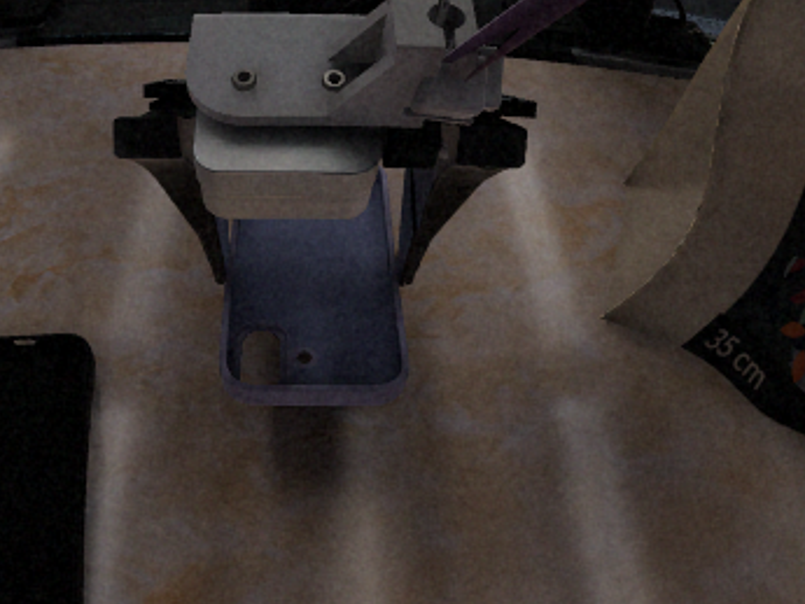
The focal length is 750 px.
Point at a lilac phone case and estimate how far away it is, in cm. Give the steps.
Location: (362, 350)
Opposite edges: (224, 304), (398, 283)
Size in the image = √((398 − 224)² + (304 − 283)²) = 175 px
True size ≈ 7.6 cm
Distance from the camera = focal length × true size / size in the image = 750 × 7.6 / 175 = 32.6 cm
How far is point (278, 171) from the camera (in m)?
0.159
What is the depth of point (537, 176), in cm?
48.3
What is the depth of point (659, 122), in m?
0.553
